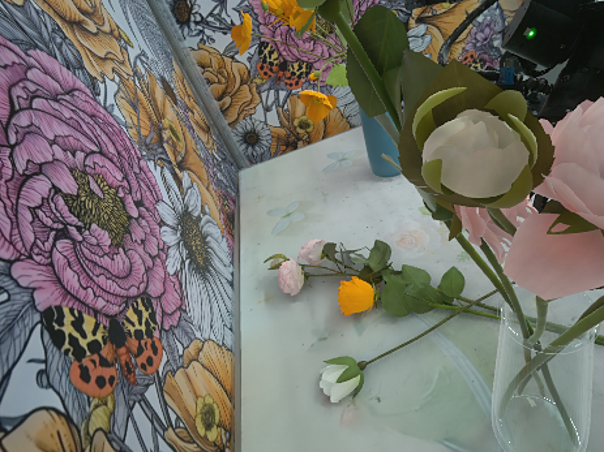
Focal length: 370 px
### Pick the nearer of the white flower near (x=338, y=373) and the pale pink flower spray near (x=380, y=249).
the white flower

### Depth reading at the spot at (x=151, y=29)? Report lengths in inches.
about 36.5 in

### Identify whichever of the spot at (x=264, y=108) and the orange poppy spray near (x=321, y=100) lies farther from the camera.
the spot at (x=264, y=108)

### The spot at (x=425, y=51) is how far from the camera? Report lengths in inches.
about 43.5 in

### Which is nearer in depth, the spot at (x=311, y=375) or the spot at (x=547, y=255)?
the spot at (x=547, y=255)

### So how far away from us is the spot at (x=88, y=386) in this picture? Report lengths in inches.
about 12.8 in

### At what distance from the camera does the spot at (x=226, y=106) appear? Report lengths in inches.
about 44.2 in

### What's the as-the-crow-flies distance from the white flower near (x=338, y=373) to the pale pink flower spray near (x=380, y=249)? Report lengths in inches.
about 8.2 in

